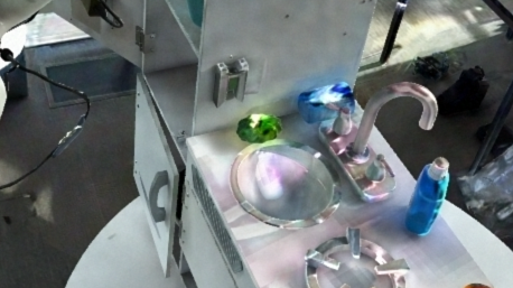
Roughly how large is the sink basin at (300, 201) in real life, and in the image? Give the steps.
Physical size: about 16.7 cm
Edges: (229, 183), (341, 183)
Apparent size = 341 - 229 = 112 px
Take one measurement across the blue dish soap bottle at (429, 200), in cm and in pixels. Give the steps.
Physical size: about 4.0 cm
Edges: (412, 194), (441, 205)
Apparent size = sqrt((441 - 412)^2 + (205 - 194)^2) = 31 px
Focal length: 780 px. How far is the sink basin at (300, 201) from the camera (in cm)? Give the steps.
Depth = focal length * physical size / apparent size = 780 * 16.7 / 112 = 116.3 cm
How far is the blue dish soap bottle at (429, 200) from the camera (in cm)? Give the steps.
Depth = focal length * physical size / apparent size = 780 * 4.0 / 31 = 100.6 cm
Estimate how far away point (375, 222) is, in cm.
111.1
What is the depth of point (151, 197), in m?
1.337
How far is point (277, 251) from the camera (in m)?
1.063
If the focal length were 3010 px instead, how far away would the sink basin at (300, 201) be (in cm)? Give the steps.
Depth = focal length * physical size / apparent size = 3010 * 16.7 / 112 = 448.8 cm
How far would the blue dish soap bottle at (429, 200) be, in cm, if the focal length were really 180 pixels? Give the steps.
Depth = focal length * physical size / apparent size = 180 * 4.0 / 31 = 23.2 cm
